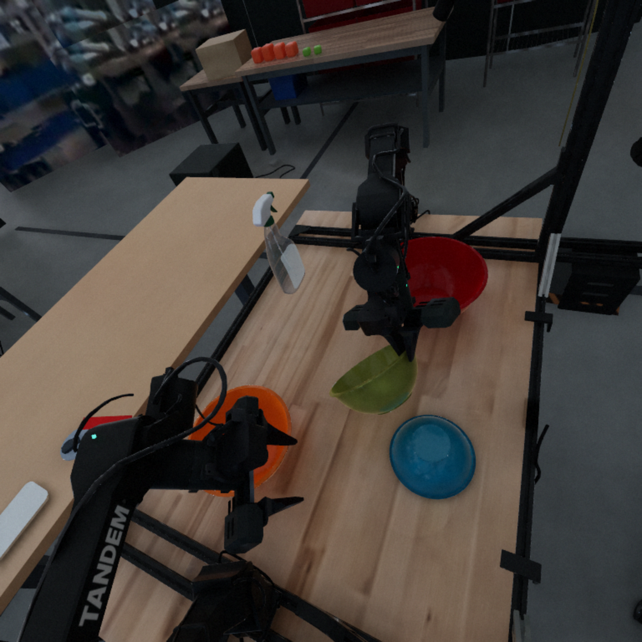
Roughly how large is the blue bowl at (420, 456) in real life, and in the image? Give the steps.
Real span ~ 15.7 cm
Edge pixels: (389, 456), (475, 456)
Span in the image = 475 - 389 = 86 px
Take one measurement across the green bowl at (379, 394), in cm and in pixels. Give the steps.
Real span ~ 14.8 cm
Edge pixels: (346, 406), (417, 359)
Span in the image = sqrt((417 - 346)**2 + (406 - 359)**2) = 85 px
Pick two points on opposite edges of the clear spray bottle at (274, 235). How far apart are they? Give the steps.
Real span ~ 28.4 cm
Edge pixels: (259, 197), (297, 290)
Span in the image = sqrt((297 - 259)**2 + (290 - 197)**2) = 100 px
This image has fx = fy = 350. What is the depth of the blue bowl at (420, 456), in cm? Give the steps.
Depth = focal length * real span / span in the image = 350 * 15.7 / 86 = 63.9 cm
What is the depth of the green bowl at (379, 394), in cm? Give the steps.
Depth = focal length * real span / span in the image = 350 * 14.8 / 85 = 60.9 cm
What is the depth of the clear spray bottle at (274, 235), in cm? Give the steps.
Depth = focal length * real span / span in the image = 350 * 28.4 / 100 = 99.4 cm
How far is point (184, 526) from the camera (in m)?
0.697
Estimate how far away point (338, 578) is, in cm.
58.2
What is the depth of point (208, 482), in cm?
41.5
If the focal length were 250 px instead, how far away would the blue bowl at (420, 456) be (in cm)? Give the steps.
Depth = focal length * real span / span in the image = 250 * 15.7 / 86 = 45.6 cm
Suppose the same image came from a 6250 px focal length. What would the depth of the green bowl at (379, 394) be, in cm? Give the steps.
Depth = focal length * real span / span in the image = 6250 * 14.8 / 85 = 1088.2 cm
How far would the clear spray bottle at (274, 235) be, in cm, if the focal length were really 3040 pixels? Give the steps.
Depth = focal length * real span / span in the image = 3040 * 28.4 / 100 = 863.4 cm
